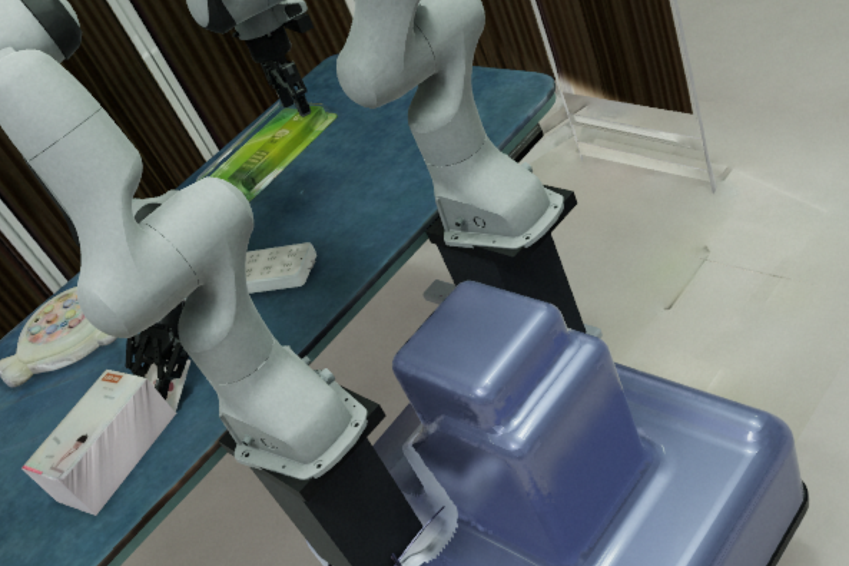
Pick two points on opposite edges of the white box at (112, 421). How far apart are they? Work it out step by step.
Actual span ≈ 13.7 cm
Endpoints: (83, 396), (146, 451)
Span in the image = √((146 - 83)² + (451 - 396)²) = 84 px
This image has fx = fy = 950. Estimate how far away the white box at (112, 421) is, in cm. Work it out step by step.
Depth = focal length · actual span / span in the image = 950 · 13.7 / 84 = 154.9 cm
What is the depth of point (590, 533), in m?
1.514
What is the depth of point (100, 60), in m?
2.238
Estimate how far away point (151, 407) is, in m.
1.528
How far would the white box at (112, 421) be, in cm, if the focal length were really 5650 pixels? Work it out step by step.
Depth = focal length · actual span / span in the image = 5650 · 13.7 / 84 = 921.5 cm
